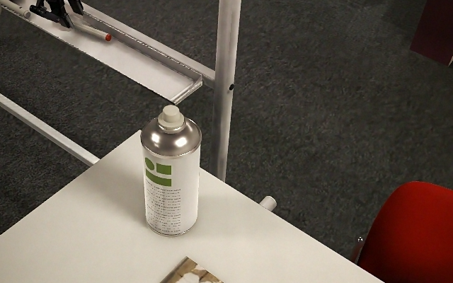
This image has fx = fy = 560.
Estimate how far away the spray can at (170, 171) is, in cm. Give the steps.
True span ≈ 6.2 cm
Endpoints: (143, 171), (199, 171)
Span in the image = 199 - 143 = 56 px
Distance from the camera = focal length · true span / span in the image = 560 · 6.2 / 56 = 62.0 cm
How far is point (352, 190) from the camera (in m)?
1.720
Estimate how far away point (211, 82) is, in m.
0.974
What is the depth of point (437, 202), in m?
0.727
